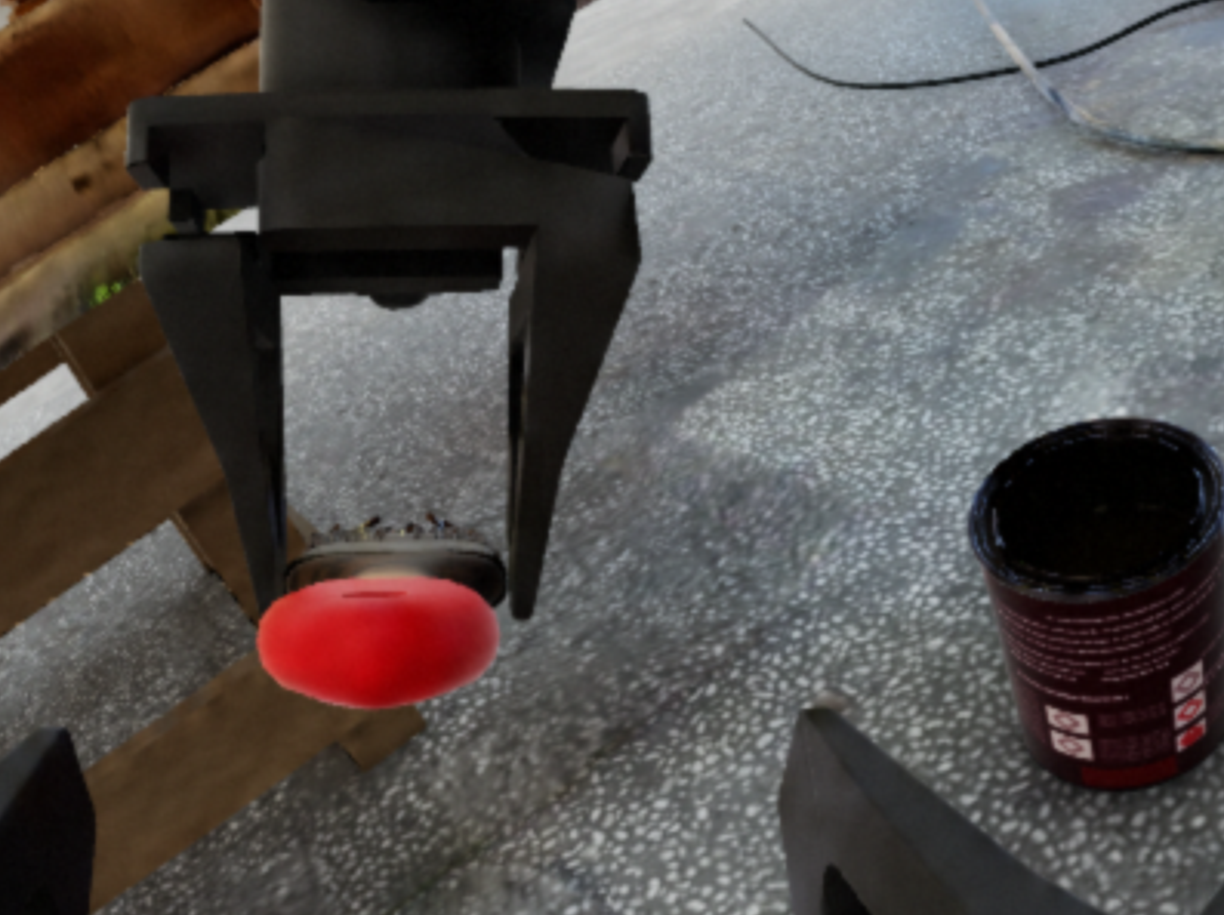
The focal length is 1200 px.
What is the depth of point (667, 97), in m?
1.592
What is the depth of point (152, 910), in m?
0.666
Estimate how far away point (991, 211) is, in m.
0.911
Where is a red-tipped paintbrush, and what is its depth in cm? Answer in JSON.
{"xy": [430, 642], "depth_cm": 11.7}
